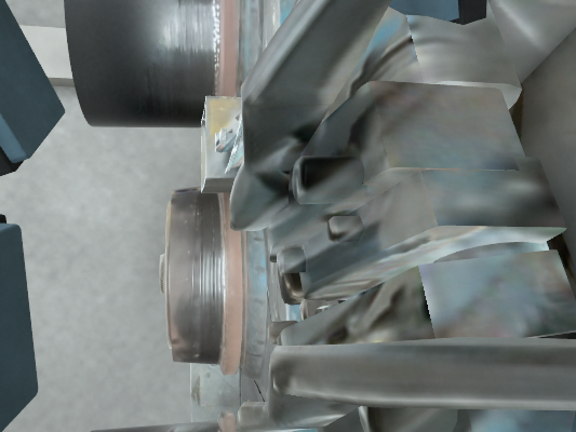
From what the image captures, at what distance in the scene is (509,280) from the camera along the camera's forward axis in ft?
0.392

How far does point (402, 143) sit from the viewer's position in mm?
135

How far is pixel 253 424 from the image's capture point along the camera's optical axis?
0.125 meters

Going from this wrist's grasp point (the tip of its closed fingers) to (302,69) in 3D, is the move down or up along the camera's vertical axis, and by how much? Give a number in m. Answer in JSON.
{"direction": "up", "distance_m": 0.051}

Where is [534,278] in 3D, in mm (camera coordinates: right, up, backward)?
(65, -16, -121)

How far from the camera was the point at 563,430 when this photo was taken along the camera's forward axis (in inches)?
4.26

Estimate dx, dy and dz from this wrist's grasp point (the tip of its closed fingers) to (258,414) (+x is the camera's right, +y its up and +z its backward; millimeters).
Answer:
(-9, -35, -52)

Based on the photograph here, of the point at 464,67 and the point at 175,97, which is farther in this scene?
the point at 175,97

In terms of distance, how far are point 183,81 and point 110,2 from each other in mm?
267

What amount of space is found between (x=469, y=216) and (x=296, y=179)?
5.1cm

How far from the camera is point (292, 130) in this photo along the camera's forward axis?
0.131 meters

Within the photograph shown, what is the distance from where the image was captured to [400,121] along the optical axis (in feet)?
0.453

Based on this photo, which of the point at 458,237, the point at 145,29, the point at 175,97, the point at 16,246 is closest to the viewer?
the point at 16,246

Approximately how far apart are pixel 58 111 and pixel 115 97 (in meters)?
1.350

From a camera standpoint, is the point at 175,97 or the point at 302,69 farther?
the point at 175,97

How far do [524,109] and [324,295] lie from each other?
155 millimetres

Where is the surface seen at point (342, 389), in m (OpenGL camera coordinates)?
(0.009, -0.028, -0.074)

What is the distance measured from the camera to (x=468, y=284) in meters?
0.117

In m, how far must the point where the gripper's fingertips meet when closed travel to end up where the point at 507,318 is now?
0.071

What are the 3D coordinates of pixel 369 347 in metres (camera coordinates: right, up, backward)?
(0.013, -0.020, -0.070)

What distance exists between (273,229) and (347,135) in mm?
46

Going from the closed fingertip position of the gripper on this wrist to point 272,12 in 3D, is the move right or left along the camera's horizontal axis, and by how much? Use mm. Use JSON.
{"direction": "left", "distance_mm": 38}

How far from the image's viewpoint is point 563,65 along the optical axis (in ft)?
0.716

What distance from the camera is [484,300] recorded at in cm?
11.6

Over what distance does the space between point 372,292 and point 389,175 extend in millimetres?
34

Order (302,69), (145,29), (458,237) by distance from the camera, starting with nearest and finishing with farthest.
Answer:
1. (302,69)
2. (458,237)
3. (145,29)

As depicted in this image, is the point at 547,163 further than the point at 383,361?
Yes
